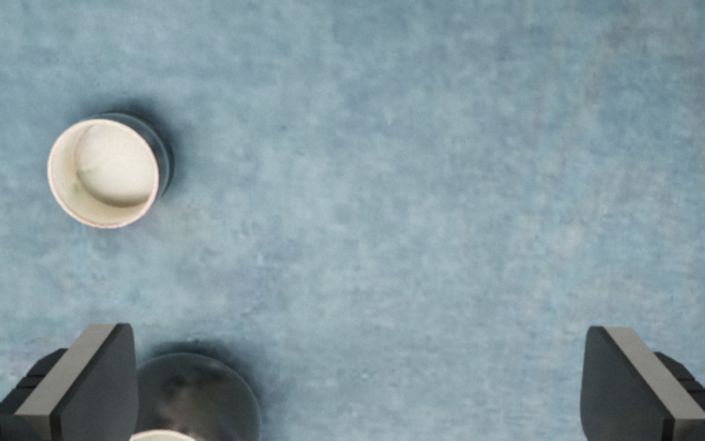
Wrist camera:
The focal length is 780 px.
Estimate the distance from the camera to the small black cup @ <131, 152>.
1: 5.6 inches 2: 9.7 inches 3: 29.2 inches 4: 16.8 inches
4
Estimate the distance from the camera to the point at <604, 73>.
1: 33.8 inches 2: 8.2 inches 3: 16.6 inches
3
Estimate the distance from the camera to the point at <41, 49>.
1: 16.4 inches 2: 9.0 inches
1
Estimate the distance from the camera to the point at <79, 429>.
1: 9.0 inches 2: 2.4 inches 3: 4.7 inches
3
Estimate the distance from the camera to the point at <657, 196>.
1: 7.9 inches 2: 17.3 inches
2
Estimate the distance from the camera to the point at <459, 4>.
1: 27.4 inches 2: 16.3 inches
2
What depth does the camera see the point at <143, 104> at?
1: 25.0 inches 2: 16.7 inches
2
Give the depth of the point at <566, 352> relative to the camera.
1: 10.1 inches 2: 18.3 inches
2
